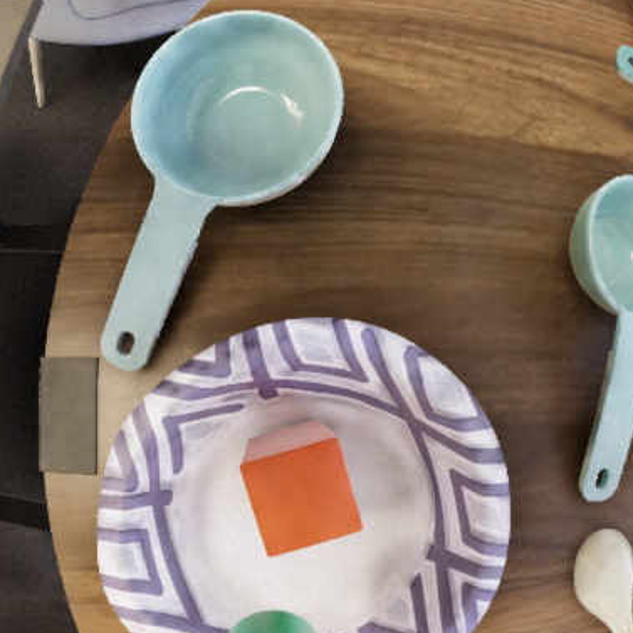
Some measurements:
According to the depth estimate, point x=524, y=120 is 9.4 inches from the camera.
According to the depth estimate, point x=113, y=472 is 6.3 inches from the camera.
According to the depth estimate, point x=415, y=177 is 8.9 inches from the camera.
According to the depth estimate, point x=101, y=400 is 7.8 inches from the camera.
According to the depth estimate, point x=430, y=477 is 7.5 inches from the camera.
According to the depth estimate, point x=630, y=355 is 7.6 inches from the camera.
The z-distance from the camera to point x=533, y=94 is 9.5 inches.
